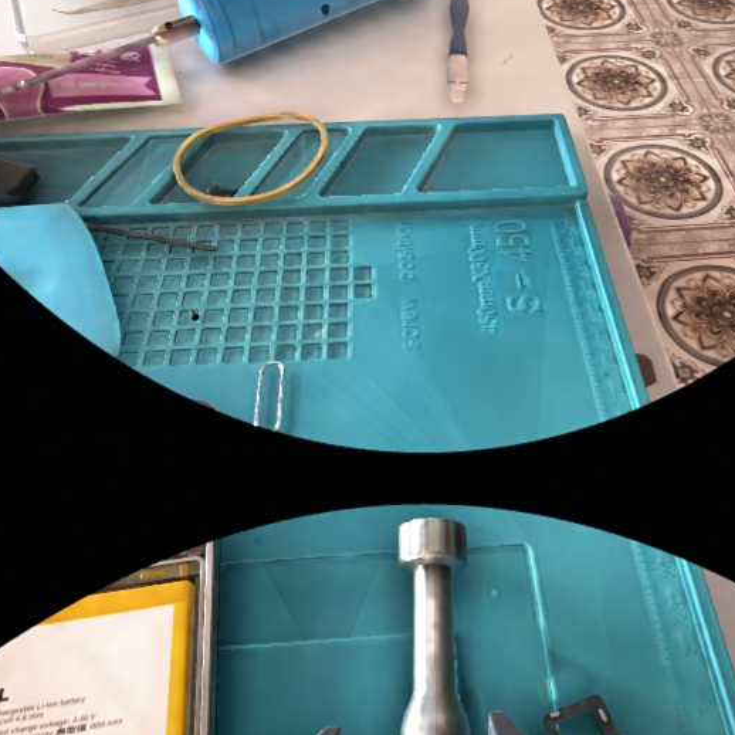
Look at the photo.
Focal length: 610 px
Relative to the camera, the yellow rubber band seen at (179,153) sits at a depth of 237 millimeters.
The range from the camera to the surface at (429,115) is 263 millimeters.
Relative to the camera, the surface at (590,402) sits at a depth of 172 millimeters.
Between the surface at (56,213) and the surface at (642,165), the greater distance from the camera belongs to the surface at (642,165).
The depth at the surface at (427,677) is 122 millimeters.
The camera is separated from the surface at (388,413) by 175 millimeters.
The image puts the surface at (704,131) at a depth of 1462 millimeters.
